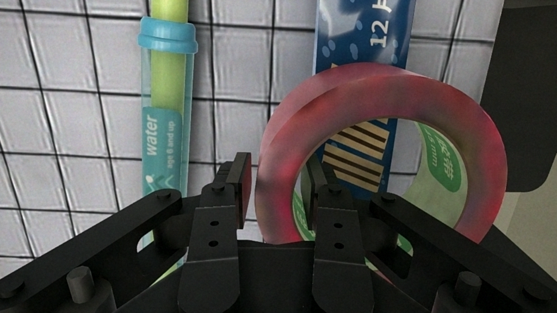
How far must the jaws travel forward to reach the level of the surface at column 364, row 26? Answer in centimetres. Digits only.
1.9
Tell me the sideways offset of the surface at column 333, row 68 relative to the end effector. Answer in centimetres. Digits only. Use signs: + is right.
2.8
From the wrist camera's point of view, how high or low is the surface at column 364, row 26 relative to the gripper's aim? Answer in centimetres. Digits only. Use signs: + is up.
6.9
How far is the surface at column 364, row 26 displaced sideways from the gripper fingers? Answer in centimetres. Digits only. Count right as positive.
4.2
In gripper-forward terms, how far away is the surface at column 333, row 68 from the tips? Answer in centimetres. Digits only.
1.7
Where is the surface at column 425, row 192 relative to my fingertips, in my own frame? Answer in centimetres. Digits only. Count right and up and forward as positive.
[8.0, -1.3, 0.7]
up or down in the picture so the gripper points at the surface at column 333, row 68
up
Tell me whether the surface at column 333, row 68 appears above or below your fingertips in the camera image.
above
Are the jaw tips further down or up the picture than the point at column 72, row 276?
up
